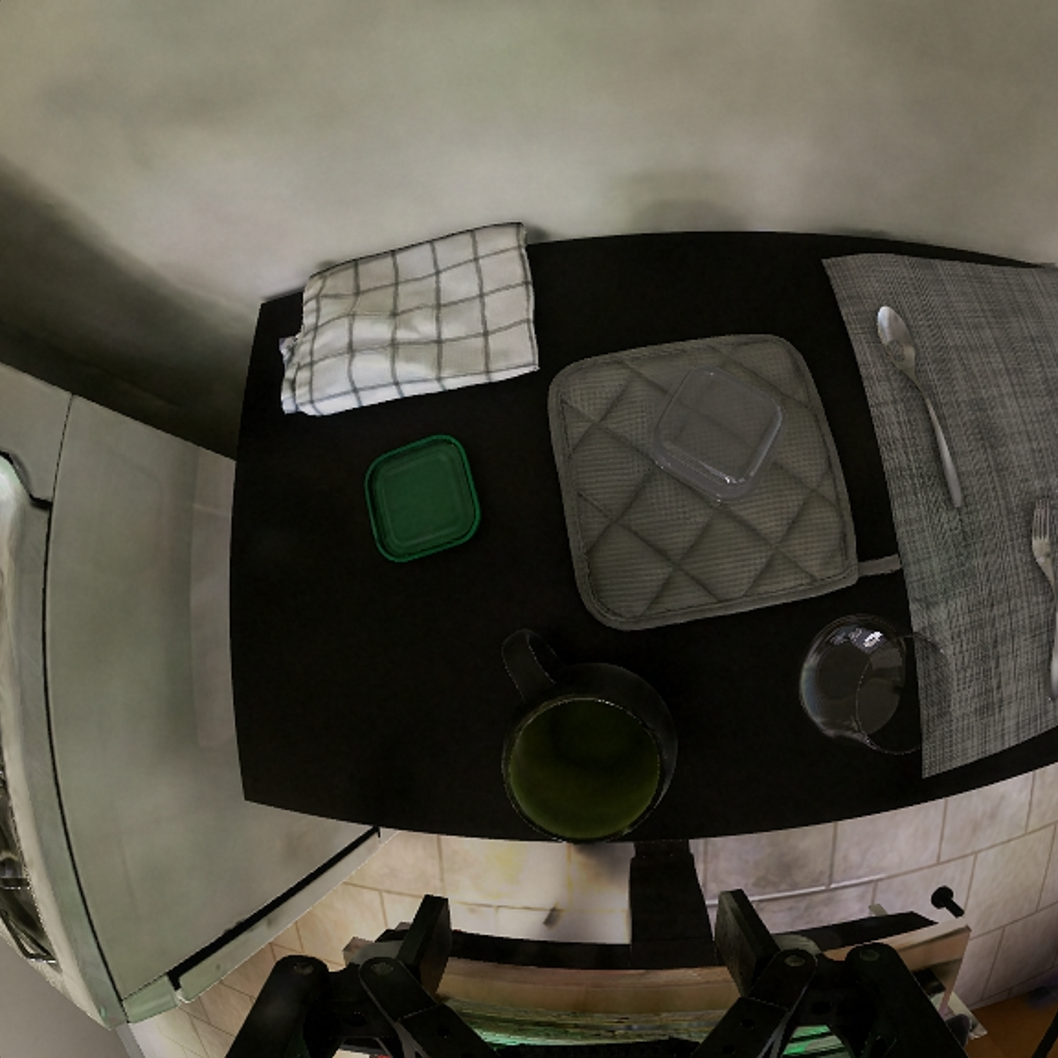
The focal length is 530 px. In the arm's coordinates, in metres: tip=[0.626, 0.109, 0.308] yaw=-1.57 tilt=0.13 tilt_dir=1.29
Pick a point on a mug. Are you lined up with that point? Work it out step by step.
Mug: at (618, 742)
Going straight down, the gripper lands at: (611, 747)
Offset right in the picture ≈ 0.004 m
Offset up in the picture ≈ 0.003 m
Picture right, in the arm's axes = (cos(yaw), sin(yaw)) = (cos(-1.57), sin(-1.57)) = (0.001, -1.000)
Picture up, in the arm's axes = (-sin(yaw), cos(yaw)) = (1.000, 0.001)
Move = offset right × picture right + offset up × picture up = 0.004 × (0.001, -1.000) + 0.003 × (1.000, 0.001) = (0.003, -0.004) m
New position = tip + move = (0.626, 0.109) + (0.003, -0.004) = (0.629, 0.105) m
Length of the move = √(0.003² + (-0.004)²) = 0.005 m
Lined up (within 0.02 m)? 0.005 < 0.02, so yes
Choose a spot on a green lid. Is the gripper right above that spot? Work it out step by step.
Green lid: at (423, 472)
Going straight down, the gripper lands at: (611, 747)
Offset right in the picture ≈ -0.145 m
Offset up in the picture ≈ 0.204 m
Picture right, in the arm's axes = (cos(yaw), sin(yaw)) = (cos(-1.57), sin(-1.57)) = (0.001, -1.000)
Picture up, in the arm's axes = (-sin(yaw), cos(yaw)) = (1.000, 0.001)
Move = offset right × picture right + offset up × picture up = -0.145 × (0.001, -1.000) + 0.204 × (1.000, 0.001) = (0.204, 0.145) m
New position = tip + move = (0.626, 0.109) + (0.204, 0.145) = (0.830, 0.254) m
Length of the move = √(0.204² + 0.145²) = 0.250 m
Lined up (within 0.02 m)? 0.250 ≥ 0.02, so no
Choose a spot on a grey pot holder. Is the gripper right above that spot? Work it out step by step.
Grey pot holder: at (675, 540)
Going straight down, the gripper lands at: (611, 747)
Offset right in the picture ≈ 0.045 m
Offset up in the picture ≈ 0.146 m
Picture right, in the arm's axes = (cos(yaw), sin(yaw)) = (cos(-1.57), sin(-1.57)) = (0.001, -1.000)
Picture up, in the arm's axes = (-sin(yaw), cos(yaw)) = (1.000, 0.001)
Move = offset right × picture right + offset up × picture up = 0.045 × (0.001, -1.000) + 0.146 × (1.000, 0.001) = (0.146, -0.045) m
New position = tip + move = (0.626, 0.109) + (0.146, -0.045) = (0.772, 0.064) m
Length of the move = √(0.146² + (-0.045)²) = 0.153 m
Lined up (within 0.02 m)? 0.153 ≥ 0.02, so no
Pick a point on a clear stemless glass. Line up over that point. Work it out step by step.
Clear stemless glass: at (860, 667)
Going straight down, the gripper lands at: (611, 747)
Offset right in the picture ≈ 0.141 m
Offset up in the picture ≈ 0.063 m
Picture right, in the arm's axes = (cos(yaw), sin(yaw)) = (cos(-1.57), sin(-1.57)) = (0.001, -1.000)
Picture up, in the arm's axes = (-sin(yaw), cos(yaw)) = (1.000, 0.001)
Move = offset right × picture right + offset up × picture up = 0.141 × (0.001, -1.000) + 0.063 × (1.000, 0.001) = (0.063, -0.141) m
New position = tip + move = (0.626, 0.109) + (0.063, -0.141) = (0.689, -0.032) m
Length of the move = √(0.063² + (-0.141)²) = 0.154 m
Lined up already (within 0.02 m)? 0.154 ≥ 0.02, so no
